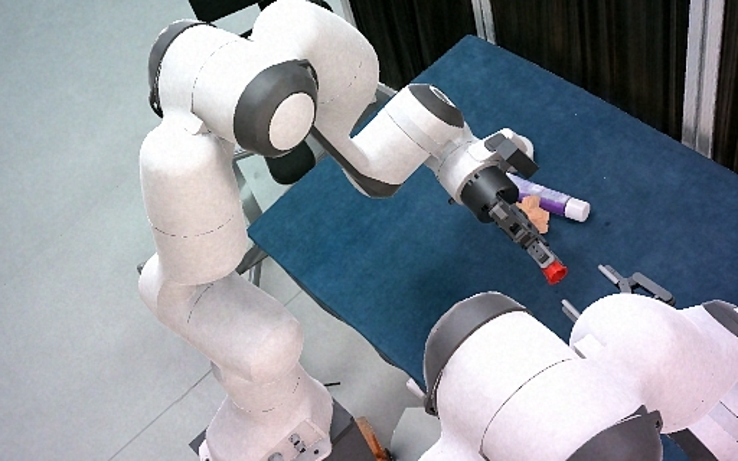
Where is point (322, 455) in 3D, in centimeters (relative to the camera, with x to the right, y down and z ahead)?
(-7.1, 34.1, 153.8)

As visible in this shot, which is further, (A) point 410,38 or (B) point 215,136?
(A) point 410,38

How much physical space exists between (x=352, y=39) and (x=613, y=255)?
2.160 feet

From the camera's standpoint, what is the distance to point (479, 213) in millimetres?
1456

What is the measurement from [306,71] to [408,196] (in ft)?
2.33

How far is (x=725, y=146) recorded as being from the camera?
6.443 ft

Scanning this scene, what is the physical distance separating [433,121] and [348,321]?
419mm

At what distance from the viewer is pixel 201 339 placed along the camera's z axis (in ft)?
4.19

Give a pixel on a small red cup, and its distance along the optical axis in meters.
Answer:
(552, 277), 1.411 meters

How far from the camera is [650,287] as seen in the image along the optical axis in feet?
4.25

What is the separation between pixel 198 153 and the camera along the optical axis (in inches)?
43.58

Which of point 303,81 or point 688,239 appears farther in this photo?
point 688,239

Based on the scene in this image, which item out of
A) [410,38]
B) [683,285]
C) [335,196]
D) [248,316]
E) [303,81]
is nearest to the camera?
[303,81]

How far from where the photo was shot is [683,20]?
177.7 centimetres

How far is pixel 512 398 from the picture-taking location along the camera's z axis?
0.78m

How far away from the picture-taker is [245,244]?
1.23 m

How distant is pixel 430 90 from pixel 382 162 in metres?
0.12

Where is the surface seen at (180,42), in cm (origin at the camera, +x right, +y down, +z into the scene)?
(-21.0, -21.0, 113.4)
